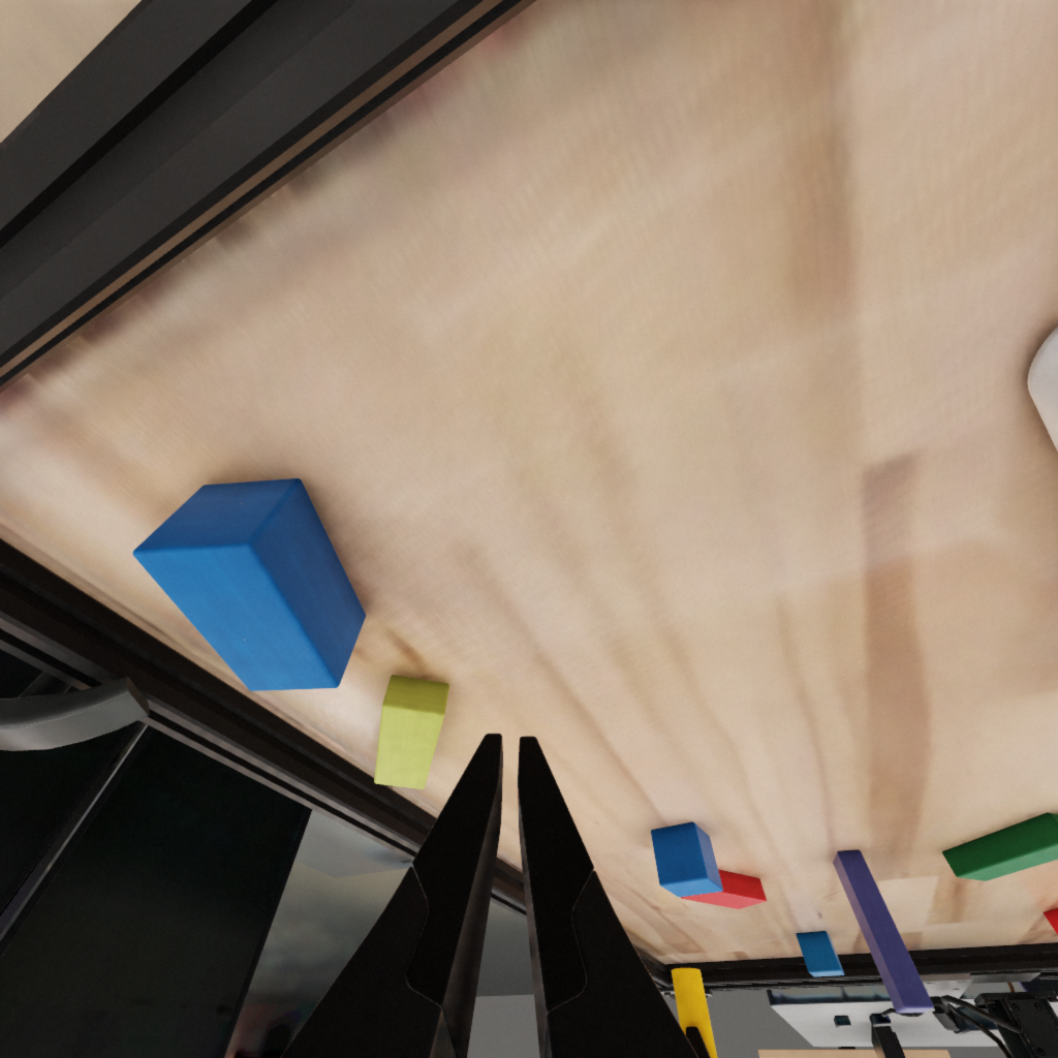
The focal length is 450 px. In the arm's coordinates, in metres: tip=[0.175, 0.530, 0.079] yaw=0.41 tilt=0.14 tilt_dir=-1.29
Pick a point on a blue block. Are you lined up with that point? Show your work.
Blue block: at (685, 872)
Going straight down, the gripper lands at: (519, 577)
Gap right in the image ≈ 0.098 m
Gap up in the image ≈ -0.223 m
Image right, in the arm's axes = (cos(yaw), sin(yaw)) = (cos(0.41), sin(0.41)) = (0.917, 0.399)
Image up, in the arm's axes = (-sin(yaw), cos(yaw)) = (-0.399, 0.917)
Move = gap right × image right + gap up × image up = 0.098 × (0.917, 0.399) + (-0.223) × (-0.399, 0.917) = (0.179, -0.165) m
Goal = tip + move = (0.175, 0.530) + (0.179, -0.165) = (0.354, 0.365) m
Distance to move = √(0.179² + (-0.165)²) = 0.243 m
Lined up (within 0.02 m)? 0.243 ≥ 0.02, so no
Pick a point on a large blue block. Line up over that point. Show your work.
Large blue block: at (290, 610)
Going straight down, the gripper lands at: (519, 577)
Gap right in the image ≈ -0.060 m
Gap up in the image ≈ 0.016 m, ignoring height (the point only appears below the landing spot because of the viewpoint)
Image right, in the arm's axes = (cos(yaw), sin(yaw)) = (cos(0.41), sin(0.41)) = (0.917, 0.399)
Image up, in the arm's axes = (-sin(yaw), cos(yaw)) = (-0.399, 0.917)
Move = gap right × image right + gap up × image up = -0.060 × (0.917, 0.399) + 0.016 × (-0.399, 0.917) = (-0.061, -0.009) m
Goal = tip + move = (0.175, 0.530) + (-0.061, -0.009) = (0.114, 0.521) m
Distance to move = √((-0.061)² + (-0.009)²) = 0.062 m
Lined up before moving (within 0.02 m)? 0.062 ≥ 0.02, so no
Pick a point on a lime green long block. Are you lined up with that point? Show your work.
Lime green long block: at (410, 753)
Going straight down, the gripper lands at: (519, 577)
Gap right in the image ≈ -0.049 m
Gap up in the image ≈ -0.098 m
Image right, in the arm's axes = (cos(yaw), sin(yaw)) = (cos(0.41), sin(0.41)) = (0.917, 0.399)
Image up, in the arm's axes = (-sin(yaw), cos(yaw)) = (-0.399, 0.917)
Move = gap right × image right + gap up × image up = -0.049 × (0.917, 0.399) + (-0.098) × (-0.399, 0.917) = (-0.006, -0.109) m
Goal = tip + move = (0.175, 0.530) + (-0.006, -0.109) = (0.169, 0.421) m
Distance to move = √((-0.006)² + (-0.109)²) = 0.109 m
Lined up (within 0.02 m)? 0.109 ≥ 0.02, so no
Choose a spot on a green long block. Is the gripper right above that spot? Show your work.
Green long block: at (1035, 844)
Going straight down, the gripper lands at: (519, 577)
Gap right in the image ≈ 0.306 m
Gap up in the image ≈ -0.206 m
Image right, in the arm's axes = (cos(yaw), sin(yaw)) = (cos(0.41), sin(0.41)) = (0.917, 0.399)
Image up, in the arm's axes = (-sin(yaw), cos(yaw)) = (-0.399, 0.917)
Move = gap right × image right + gap up × image up = 0.306 × (0.917, 0.399) + (-0.206) × (-0.399, 0.917) = (0.363, -0.067) m
Goal = tip + move = (0.175, 0.530) + (0.363, -0.067) = (0.538, 0.463) m
Distance to move = √(0.363² + (-0.067)²) = 0.369 m
Lined up (within 0.02 m)? 0.369 ≥ 0.02, so no
